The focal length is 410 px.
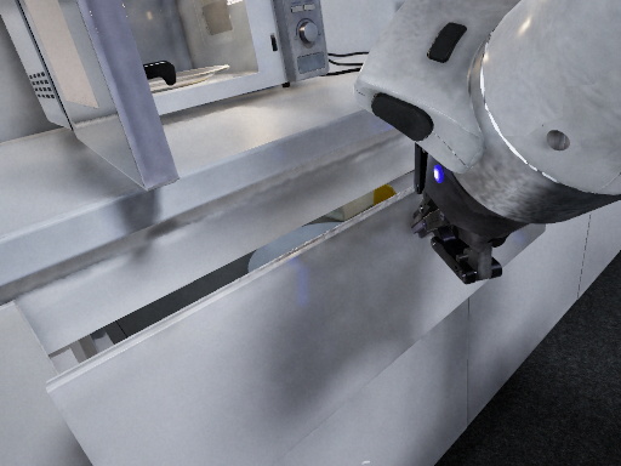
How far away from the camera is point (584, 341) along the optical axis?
4.149 ft

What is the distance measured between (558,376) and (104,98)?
1330 millimetres

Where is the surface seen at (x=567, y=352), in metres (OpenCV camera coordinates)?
(0.778, 0.362, 1.238)

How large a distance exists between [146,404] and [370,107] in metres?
0.216

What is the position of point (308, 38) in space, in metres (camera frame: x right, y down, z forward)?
(-0.003, -0.333, 0.697)

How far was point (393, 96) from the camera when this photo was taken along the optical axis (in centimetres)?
17.9

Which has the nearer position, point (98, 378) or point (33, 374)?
point (98, 378)

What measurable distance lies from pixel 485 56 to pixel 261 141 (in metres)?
0.286

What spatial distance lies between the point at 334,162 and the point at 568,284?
3.198 feet

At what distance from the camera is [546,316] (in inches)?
42.85

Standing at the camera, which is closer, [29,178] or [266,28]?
[29,178]

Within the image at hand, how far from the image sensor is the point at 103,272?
1.165 feet

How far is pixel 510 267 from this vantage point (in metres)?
0.854

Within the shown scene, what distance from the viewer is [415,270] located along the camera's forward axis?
15.85 inches

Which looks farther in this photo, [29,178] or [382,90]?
[29,178]

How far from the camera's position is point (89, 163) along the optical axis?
0.460 metres

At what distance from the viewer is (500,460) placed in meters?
0.984

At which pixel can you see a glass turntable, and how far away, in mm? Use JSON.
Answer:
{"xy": [178, 75], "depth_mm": 819}
